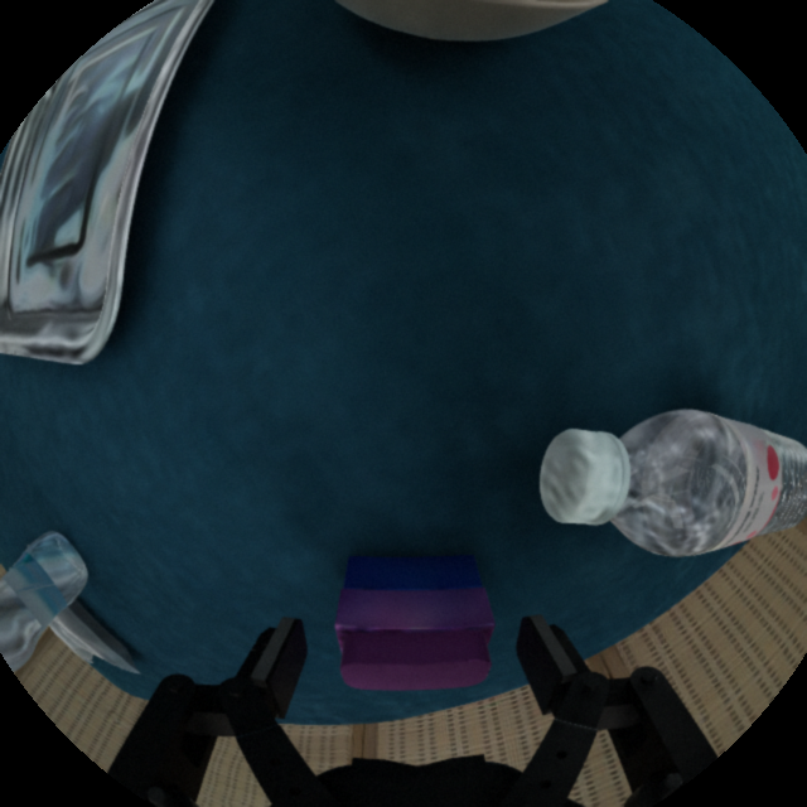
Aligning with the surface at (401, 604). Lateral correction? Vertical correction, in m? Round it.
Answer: Left 0.00 metres, then up 0.01 metres
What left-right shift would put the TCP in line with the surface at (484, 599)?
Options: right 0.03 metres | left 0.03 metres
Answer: right 0.03 metres
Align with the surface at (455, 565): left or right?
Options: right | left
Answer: right
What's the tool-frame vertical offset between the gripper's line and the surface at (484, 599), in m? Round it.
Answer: Up 0.01 metres
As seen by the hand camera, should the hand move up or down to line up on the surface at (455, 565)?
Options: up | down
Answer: up
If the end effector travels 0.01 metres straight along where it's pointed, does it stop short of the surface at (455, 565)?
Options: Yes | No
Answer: Yes
